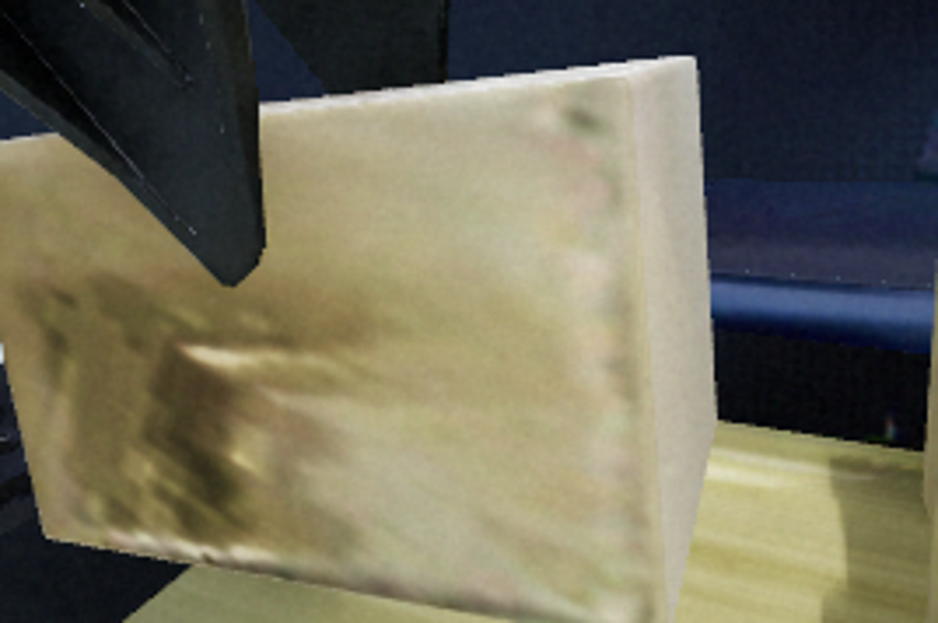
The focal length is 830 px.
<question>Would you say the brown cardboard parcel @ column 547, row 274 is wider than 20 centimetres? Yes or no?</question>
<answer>no</answer>
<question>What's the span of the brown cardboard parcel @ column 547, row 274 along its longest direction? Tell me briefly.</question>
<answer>Maybe 14.8 centimetres.</answer>
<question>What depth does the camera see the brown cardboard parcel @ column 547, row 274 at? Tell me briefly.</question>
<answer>Estimated at 12.4 centimetres.</answer>
